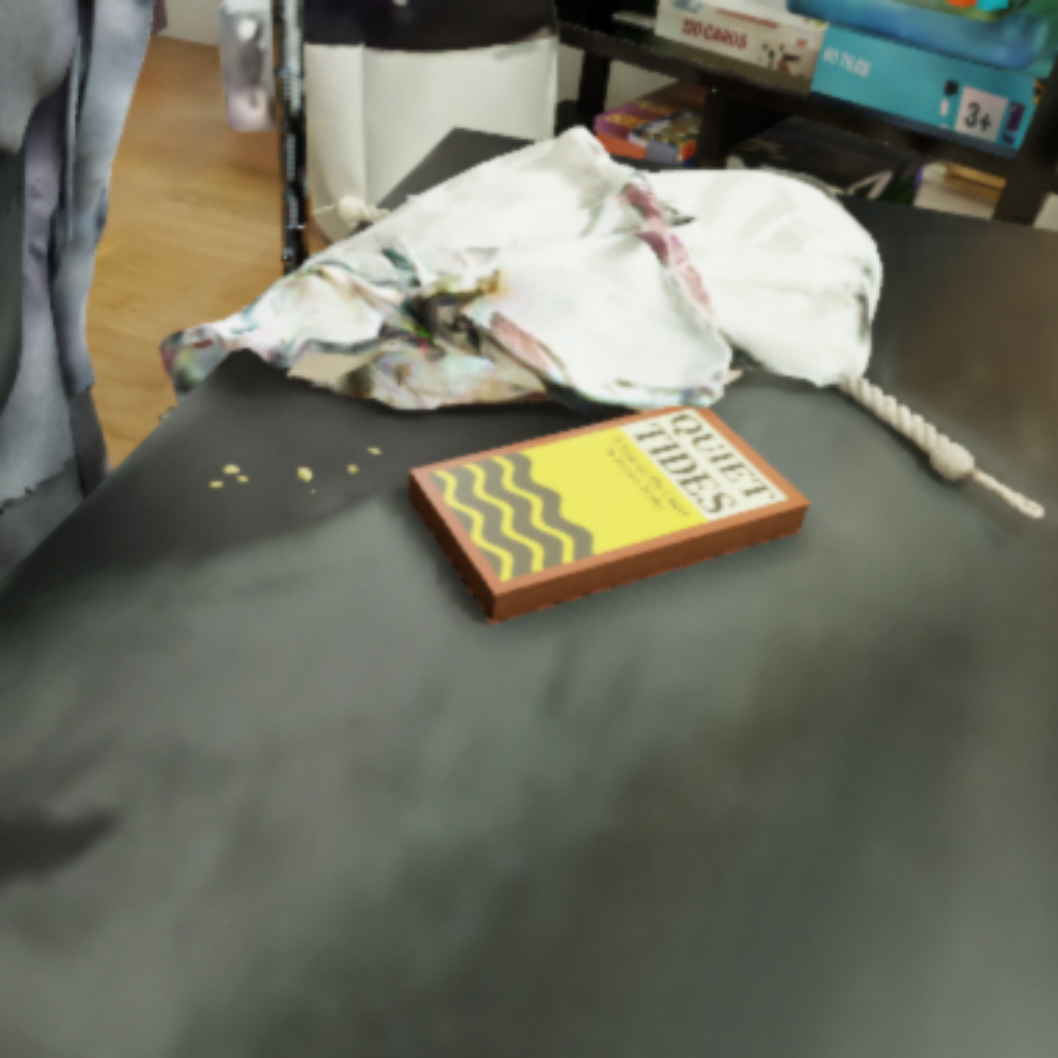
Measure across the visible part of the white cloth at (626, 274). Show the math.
Actual span ≈ 36.0 cm
Opposite edges: (304, 262), (879, 285)
Span in pixels = √((879 - 304)² + (285 - 262)²) = 575 px
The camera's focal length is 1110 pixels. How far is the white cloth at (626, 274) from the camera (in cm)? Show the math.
Distance = focal length × actual span / span in pixels = 1110 × 36.0 / 575 = 69.5 cm
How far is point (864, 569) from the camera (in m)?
0.569
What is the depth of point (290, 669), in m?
0.511
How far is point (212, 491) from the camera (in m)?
0.607
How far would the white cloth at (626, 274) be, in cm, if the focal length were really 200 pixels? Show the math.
Distance = focal length × actual span / span in pixels = 200 × 36.0 / 575 = 12.5 cm
